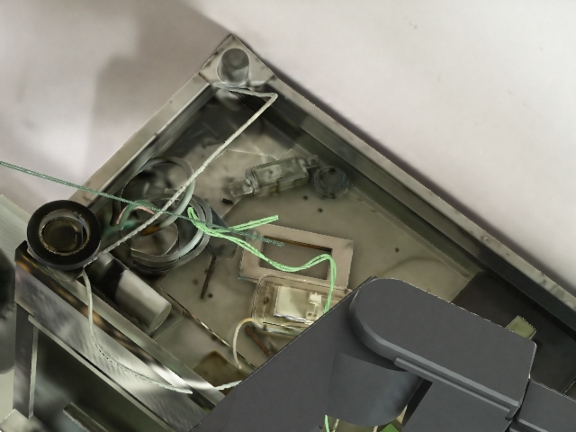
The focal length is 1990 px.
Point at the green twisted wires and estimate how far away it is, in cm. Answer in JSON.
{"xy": [292, 269], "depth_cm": 189.5}
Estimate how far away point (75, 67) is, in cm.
244.6
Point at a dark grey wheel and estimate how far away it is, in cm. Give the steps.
Position in the image: (328, 184)
Edges: (313, 182), (348, 182)
Size in pixels = 348 - 313 = 35 px
True size ≈ 3.8 cm
Distance = focal length * true size / size in pixels = 1990 * 3.8 / 35 = 216.1 cm
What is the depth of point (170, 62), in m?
2.284
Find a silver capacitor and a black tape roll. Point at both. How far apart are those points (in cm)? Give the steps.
Silver capacitor: at (118, 281), depth ≈ 203.1 cm
Black tape roll: at (82, 257), depth ≈ 196.1 cm
Offset in the image plane ≈ 3.9 cm
Depth offset = 203.1 - 196.1 = 7.0 cm
Straight-line distance = sqrt(offset in the image plane^2 + depth offset^2) = sqrt(3.9^2 + 7.0^2) = 8.0 cm
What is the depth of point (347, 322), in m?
1.720
